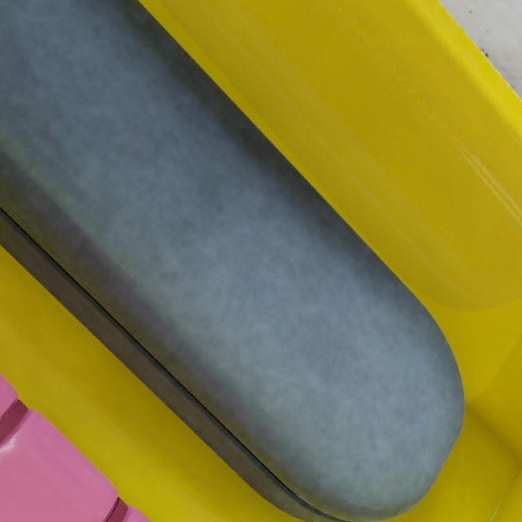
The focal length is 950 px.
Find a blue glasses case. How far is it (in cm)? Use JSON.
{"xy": [143, 259], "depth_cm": 19.6}
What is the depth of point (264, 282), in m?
0.207
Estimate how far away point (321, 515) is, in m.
0.219
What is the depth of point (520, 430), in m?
0.267
